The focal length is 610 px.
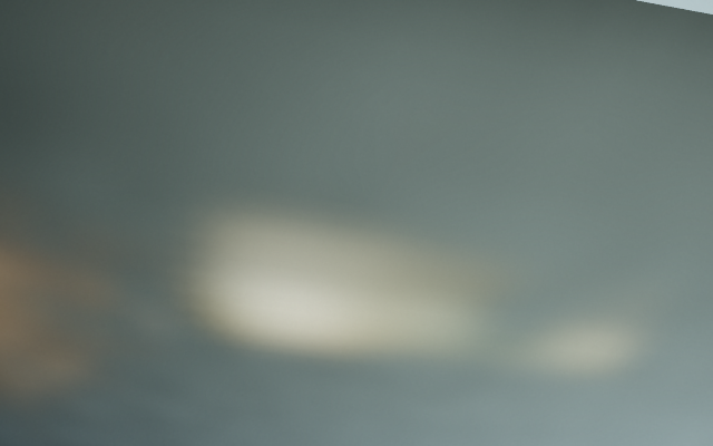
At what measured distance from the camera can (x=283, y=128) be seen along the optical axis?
719mm

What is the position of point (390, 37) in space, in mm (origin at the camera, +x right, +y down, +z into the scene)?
(36, -194, 635)

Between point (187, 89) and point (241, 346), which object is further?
point (241, 346)

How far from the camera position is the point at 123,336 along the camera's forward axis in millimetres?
1023

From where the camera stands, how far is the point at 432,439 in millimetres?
1227

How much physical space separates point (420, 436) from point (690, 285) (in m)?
0.596

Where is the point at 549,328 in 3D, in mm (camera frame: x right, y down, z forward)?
(306, 167, 962)

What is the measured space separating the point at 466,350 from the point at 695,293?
355 millimetres

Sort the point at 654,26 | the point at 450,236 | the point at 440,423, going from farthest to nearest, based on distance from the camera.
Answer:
the point at 440,423
the point at 450,236
the point at 654,26

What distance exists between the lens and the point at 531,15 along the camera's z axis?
0.612 metres

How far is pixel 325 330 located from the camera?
0.989 metres

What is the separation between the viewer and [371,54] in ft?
2.128

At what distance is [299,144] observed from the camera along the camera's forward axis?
73.4 centimetres

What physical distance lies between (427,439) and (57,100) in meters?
0.923

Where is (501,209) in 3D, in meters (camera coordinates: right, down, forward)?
(0.190, -0.018, 0.793)

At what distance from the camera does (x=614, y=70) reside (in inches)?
25.62

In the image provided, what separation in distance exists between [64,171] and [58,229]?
0.114m

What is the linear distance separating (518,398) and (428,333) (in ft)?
0.850

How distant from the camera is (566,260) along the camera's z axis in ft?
2.802

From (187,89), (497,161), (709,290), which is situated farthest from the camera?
(709,290)

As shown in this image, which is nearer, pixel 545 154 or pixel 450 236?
pixel 545 154

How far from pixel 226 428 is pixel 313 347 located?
0.349 metres

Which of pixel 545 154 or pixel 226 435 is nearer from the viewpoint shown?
pixel 545 154
